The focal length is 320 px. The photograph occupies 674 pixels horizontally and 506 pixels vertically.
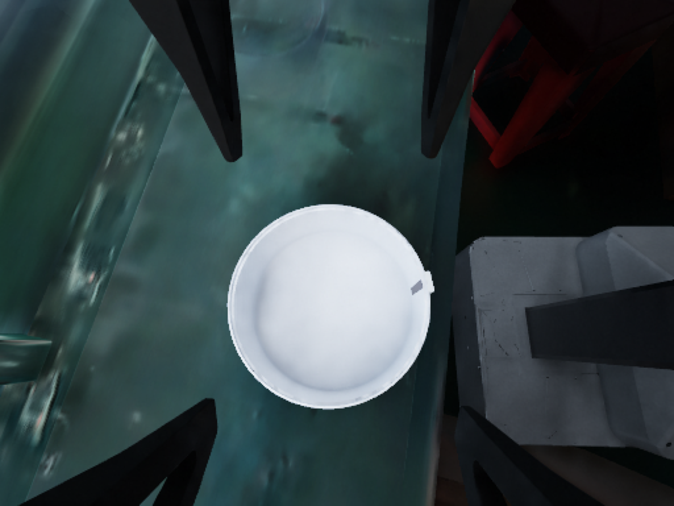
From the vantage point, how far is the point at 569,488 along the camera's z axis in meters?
0.063

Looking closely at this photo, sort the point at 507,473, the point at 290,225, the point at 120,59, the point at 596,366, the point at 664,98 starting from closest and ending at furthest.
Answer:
1. the point at 507,473
2. the point at 290,225
3. the point at 120,59
4. the point at 596,366
5. the point at 664,98

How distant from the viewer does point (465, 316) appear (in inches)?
34.96

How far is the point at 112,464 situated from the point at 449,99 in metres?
0.138

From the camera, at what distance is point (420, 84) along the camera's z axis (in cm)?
42.1

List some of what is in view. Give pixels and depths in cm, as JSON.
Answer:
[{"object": "white bowl", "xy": [345, 310], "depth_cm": 34.2}]

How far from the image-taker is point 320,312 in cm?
34.2

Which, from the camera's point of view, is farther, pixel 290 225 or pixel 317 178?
pixel 317 178

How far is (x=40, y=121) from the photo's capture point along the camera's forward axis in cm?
42.5

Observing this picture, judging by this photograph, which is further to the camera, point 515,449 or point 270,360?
point 270,360

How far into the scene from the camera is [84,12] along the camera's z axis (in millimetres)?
476

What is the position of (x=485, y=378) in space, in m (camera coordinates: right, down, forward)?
(0.356, 0.302, 0.773)

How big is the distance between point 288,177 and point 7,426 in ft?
1.262

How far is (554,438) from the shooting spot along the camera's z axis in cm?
73.4

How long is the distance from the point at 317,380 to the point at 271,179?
23.4 centimetres

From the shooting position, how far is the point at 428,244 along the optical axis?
14.27 inches

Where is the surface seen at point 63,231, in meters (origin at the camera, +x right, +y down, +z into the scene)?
(-0.325, -0.026, 0.382)

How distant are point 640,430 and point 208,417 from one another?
917 millimetres
